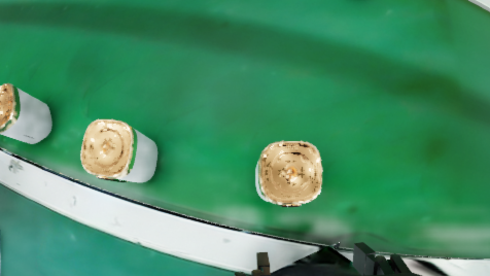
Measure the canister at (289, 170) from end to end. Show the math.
True size ≈ 5.1 cm
Opposite edges: (289, 140), (289, 207)
Size in pixels = 207 - 140 = 67 px
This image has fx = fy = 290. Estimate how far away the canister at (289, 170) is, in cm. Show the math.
Depth = focal length × true size / size in pixels = 290 × 5.1 / 67 = 22.1 cm
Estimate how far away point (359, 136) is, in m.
0.30
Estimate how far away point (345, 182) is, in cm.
29.0
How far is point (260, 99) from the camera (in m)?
0.31
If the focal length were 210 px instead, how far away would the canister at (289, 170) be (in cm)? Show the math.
Depth = focal length × true size / size in pixels = 210 × 5.1 / 67 = 16.0 cm
